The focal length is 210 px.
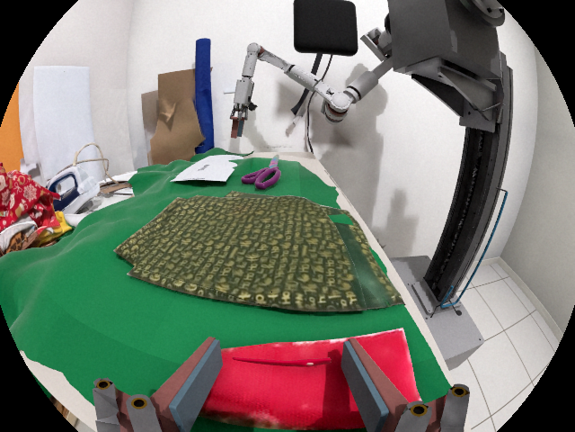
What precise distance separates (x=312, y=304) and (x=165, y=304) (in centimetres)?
13.3

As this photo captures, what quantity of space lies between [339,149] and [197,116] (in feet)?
2.210

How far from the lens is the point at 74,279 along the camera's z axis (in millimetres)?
140

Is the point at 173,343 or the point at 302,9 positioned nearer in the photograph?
the point at 173,343

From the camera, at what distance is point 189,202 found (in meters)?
0.329

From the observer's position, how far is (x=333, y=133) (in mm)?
896

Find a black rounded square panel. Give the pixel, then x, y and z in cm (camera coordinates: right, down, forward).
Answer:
[318,31], at (12.7, -75.5, 60.9)

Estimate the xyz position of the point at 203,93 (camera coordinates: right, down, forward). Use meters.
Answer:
(-0.359, -0.524, 0.728)

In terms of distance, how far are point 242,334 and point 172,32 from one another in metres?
1.268

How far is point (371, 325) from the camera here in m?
0.142

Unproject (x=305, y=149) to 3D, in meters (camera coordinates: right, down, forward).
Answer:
(0.082, -0.310, 0.936)

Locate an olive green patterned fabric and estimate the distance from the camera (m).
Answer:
(328, 266), 0.198 m

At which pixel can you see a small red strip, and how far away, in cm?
(280,363), 10.5 cm

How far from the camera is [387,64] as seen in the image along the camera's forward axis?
1.866 ft

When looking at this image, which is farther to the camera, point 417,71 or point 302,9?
point 302,9

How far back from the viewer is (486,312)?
0.846m

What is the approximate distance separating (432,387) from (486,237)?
6.086 feet

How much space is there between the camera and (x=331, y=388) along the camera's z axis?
93 millimetres

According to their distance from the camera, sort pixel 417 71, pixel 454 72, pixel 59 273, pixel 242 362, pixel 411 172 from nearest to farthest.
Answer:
pixel 242 362
pixel 59 273
pixel 454 72
pixel 417 71
pixel 411 172

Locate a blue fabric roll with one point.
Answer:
(207, 130)

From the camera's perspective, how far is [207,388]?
0.235 feet
